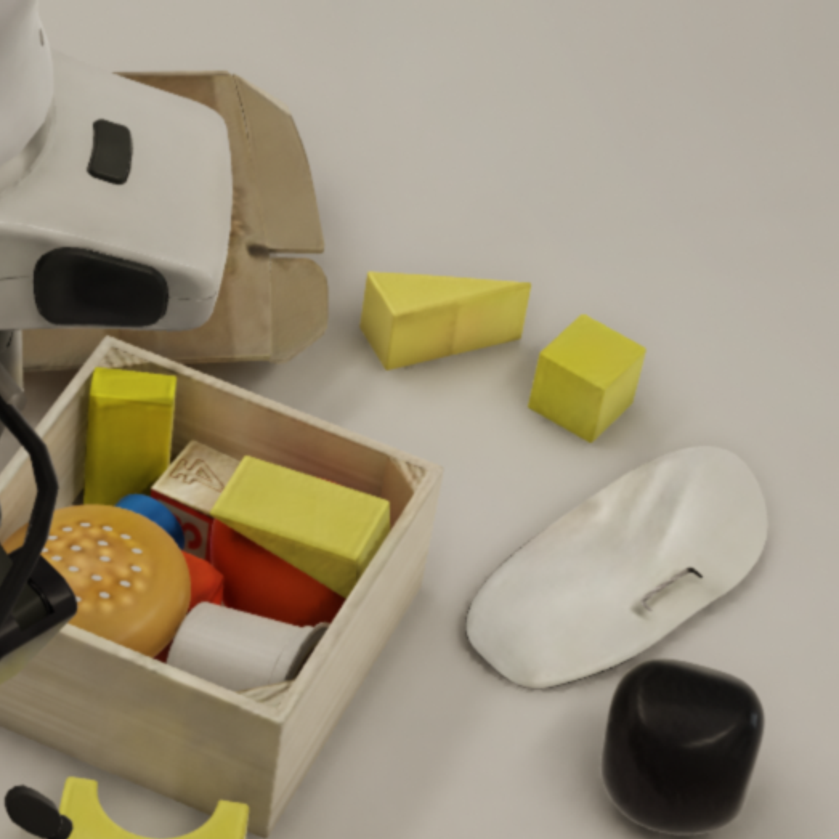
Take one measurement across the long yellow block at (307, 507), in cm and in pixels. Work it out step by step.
True size: about 3.2 cm
Endpoints: (278, 556), (325, 479)
Apparent size = sqrt((325 - 278)^2 + (556 - 479)^2) = 90 px
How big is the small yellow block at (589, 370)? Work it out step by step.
True size: about 4.1 cm
Endpoints: (559, 424), (613, 330)
Apparent size = sqrt((613 - 559)^2 + (424 - 330)^2) = 108 px
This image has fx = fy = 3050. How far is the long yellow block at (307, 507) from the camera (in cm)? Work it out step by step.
Depth = focal length * true size / apparent size = 3050 * 3.2 / 90 = 108.4 cm
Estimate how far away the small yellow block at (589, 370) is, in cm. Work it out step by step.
Depth = focal length * true size / apparent size = 3050 * 4.1 / 108 = 115.8 cm
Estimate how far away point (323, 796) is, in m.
1.028
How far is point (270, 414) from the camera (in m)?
1.070
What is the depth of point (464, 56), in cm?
131.3
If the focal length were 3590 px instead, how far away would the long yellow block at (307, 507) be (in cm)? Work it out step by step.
Depth = focal length * true size / apparent size = 3590 * 3.2 / 90 = 127.6 cm
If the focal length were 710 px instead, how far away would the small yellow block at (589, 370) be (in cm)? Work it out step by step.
Depth = focal length * true size / apparent size = 710 * 4.1 / 108 = 27.0 cm
